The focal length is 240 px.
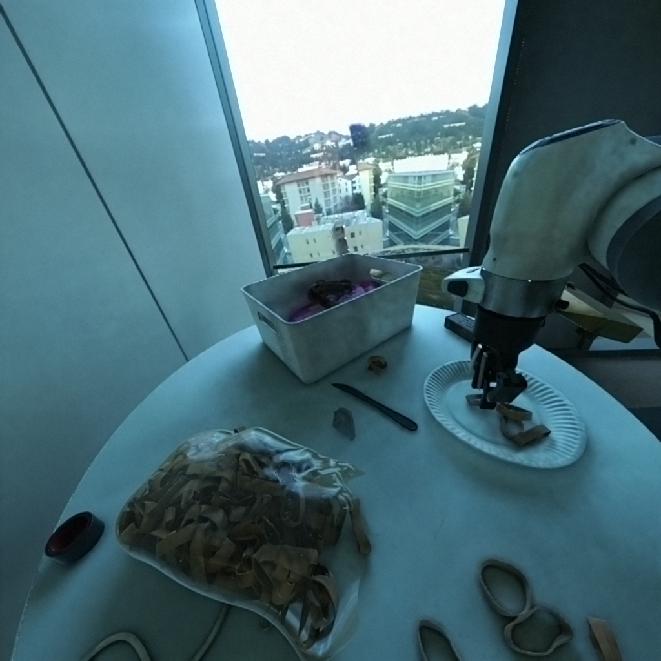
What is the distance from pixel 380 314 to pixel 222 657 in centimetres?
52.8

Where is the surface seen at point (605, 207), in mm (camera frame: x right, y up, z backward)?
(256, 115, -225)

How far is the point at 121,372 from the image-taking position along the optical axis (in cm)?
72.7

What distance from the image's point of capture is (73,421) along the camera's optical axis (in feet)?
1.992

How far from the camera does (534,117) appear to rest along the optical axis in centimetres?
131.9

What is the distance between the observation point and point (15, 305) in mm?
515

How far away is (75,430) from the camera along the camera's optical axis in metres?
0.610

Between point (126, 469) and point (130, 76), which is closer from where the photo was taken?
point (126, 469)

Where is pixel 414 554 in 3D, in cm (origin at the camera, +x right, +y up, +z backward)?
(9.4, -25.0, -26.9)

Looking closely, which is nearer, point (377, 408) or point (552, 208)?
point (552, 208)

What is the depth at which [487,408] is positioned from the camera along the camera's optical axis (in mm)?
393

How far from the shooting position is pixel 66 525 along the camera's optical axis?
1.036ft

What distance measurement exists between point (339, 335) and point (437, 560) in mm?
356

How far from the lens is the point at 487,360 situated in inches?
13.94

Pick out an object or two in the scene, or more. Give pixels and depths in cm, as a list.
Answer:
- dark brown plush (336, 287): 62.3 cm
- plastic basket (359, 321): 52.8 cm
- black plastic knife (395, 417): 42.1 cm
- rubber band (496, 562): 25.1 cm

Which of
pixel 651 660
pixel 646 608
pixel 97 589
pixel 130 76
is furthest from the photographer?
pixel 130 76

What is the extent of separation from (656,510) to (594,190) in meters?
0.364

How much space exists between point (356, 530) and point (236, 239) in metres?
1.491
